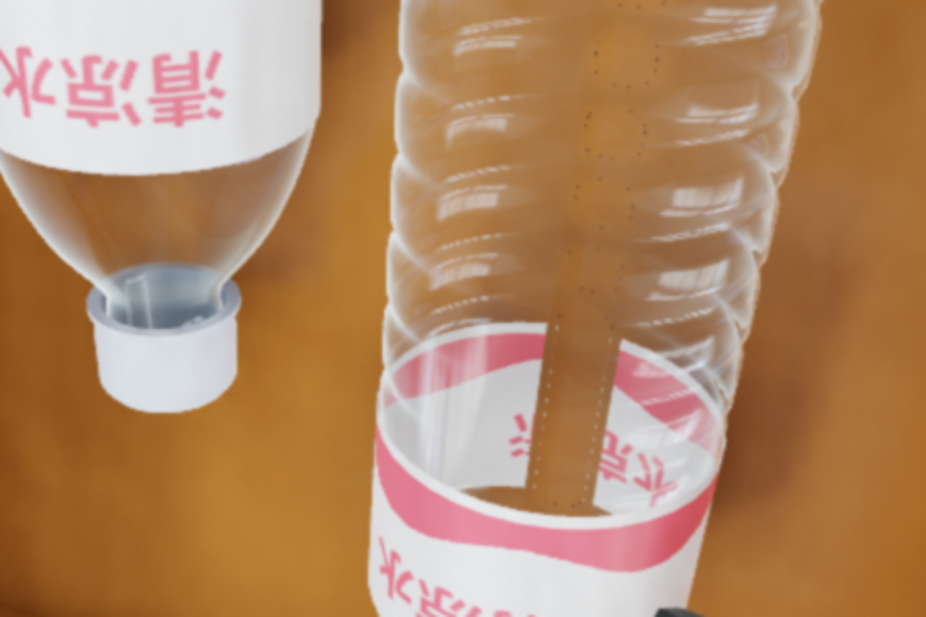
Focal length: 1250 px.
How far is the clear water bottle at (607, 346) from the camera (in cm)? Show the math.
True span ≈ 6.2 cm
Opposite edges: (382, 333), (744, 354)
Apparent span = √((744 - 382)² + (354 - 333)²) = 363 px
Distance = focal length × true span / apparent span = 1250 × 6.2 / 363 = 21.3 cm
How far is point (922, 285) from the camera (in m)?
0.236
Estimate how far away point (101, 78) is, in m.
0.210
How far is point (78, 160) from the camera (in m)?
0.219
